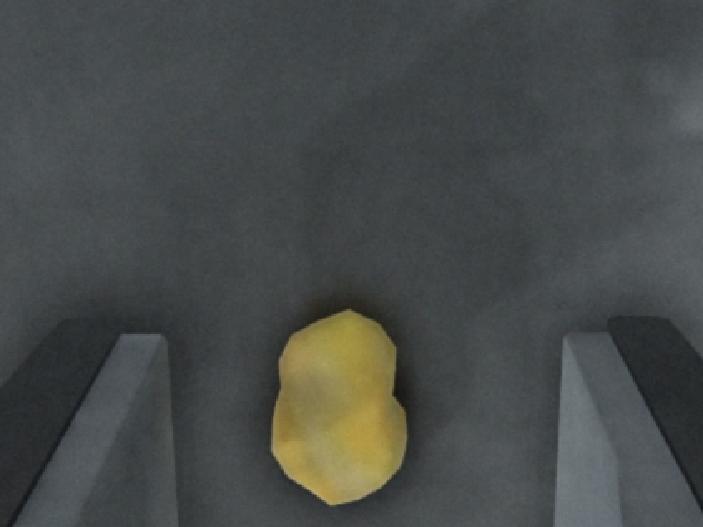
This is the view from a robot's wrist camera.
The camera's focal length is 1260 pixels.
Relative to the camera, the yellow dough crumb seen at [343, 426] sits at a depth of 97 millimeters.
In this image, the depth of point [376, 246] is roughly 99 millimeters.
In camera coordinates, point [93, 7] has a depth of 94 millimeters.
